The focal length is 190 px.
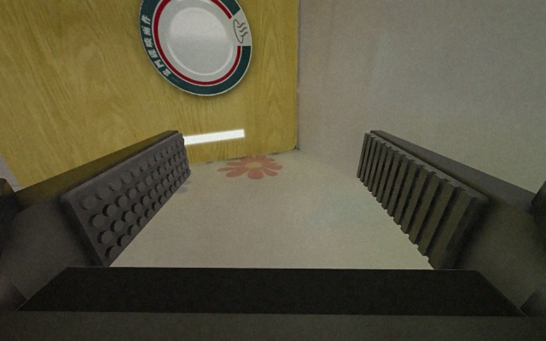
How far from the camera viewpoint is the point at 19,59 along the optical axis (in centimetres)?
32.4

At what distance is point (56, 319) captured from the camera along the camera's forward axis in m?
0.019

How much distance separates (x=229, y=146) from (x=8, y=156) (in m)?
0.408

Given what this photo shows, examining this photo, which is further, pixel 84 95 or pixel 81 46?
pixel 84 95

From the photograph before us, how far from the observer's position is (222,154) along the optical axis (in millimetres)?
484

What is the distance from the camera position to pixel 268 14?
405 millimetres

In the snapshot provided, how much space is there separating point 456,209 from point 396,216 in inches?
0.88

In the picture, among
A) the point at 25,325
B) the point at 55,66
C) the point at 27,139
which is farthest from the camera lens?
the point at 27,139

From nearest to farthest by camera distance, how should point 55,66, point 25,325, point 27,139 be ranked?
point 25,325
point 55,66
point 27,139

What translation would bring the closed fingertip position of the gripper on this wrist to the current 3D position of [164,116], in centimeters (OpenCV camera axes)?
(-23.4, -10.4, 31.3)

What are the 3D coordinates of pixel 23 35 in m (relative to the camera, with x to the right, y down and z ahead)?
(-0.406, -0.220, 0.316)

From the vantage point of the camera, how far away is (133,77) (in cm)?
37.7

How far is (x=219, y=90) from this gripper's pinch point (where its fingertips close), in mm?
361

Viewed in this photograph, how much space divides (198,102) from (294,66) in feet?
0.782

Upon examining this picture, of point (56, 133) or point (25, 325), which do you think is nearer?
point (25, 325)

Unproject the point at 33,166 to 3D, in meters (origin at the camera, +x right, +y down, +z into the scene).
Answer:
(-0.471, -0.008, 0.382)

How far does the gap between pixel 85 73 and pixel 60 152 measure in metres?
0.165

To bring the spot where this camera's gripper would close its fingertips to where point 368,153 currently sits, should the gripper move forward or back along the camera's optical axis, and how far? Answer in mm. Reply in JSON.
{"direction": "back", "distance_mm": 20}

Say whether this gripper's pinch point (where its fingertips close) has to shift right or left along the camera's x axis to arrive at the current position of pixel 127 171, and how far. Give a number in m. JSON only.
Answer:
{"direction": "left", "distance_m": 0.043}

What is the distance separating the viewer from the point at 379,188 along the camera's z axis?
0.245 ft

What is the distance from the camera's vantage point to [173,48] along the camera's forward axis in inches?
14.73

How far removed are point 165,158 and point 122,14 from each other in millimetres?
439

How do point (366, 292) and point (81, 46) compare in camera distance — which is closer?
point (366, 292)

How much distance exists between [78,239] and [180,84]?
1.355 ft

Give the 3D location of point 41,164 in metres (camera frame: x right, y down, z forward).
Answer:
(-0.459, -0.011, 0.385)

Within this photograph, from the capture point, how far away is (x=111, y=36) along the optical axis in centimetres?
34.7

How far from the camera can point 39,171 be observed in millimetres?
388
